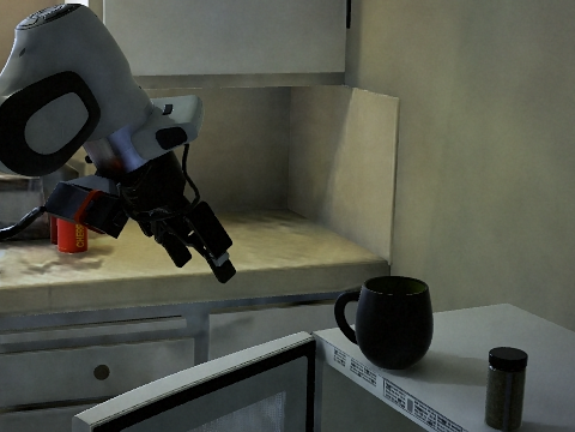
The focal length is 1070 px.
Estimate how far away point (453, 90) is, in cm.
208.2
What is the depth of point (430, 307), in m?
1.43
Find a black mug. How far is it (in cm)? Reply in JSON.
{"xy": [398, 328], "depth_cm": 139.8}
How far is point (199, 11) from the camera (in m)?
2.35
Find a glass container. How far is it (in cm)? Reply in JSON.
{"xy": [509, 397], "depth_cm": 123.9}
